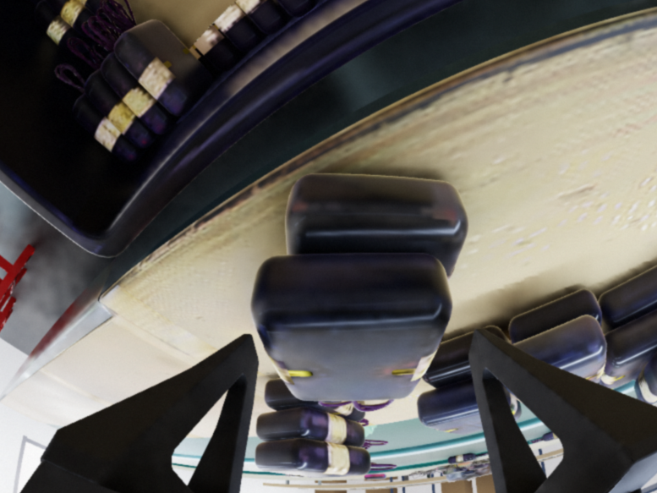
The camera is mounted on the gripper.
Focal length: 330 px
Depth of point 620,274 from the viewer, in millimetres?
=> approx. 148 millimetres
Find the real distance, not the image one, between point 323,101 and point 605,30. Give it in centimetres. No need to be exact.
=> approx. 83 centimetres
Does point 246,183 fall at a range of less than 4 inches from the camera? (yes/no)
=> no
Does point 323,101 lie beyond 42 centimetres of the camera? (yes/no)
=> yes
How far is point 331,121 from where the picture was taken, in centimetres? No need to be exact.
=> approx. 87 centimetres
